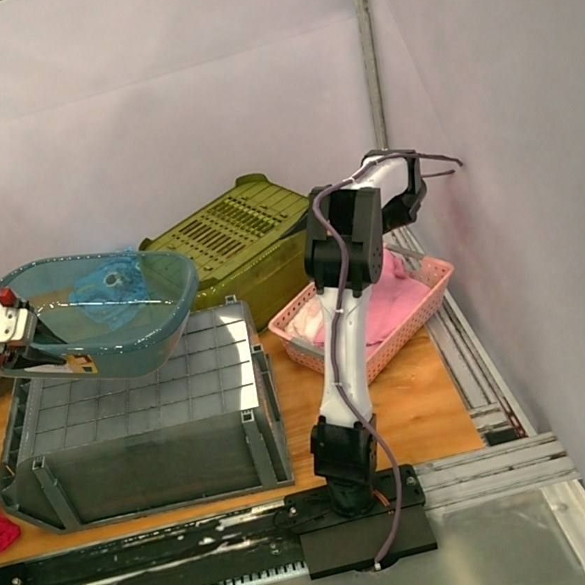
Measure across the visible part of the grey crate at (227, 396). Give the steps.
Real size ≈ 46.4 cm
Edge pixels: (2, 446), (276, 387)
Size in the image = √((276 − 2)² + (446 − 387)²) = 280 px
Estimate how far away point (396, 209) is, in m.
1.234
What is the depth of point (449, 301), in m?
1.567
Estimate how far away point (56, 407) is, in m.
1.270
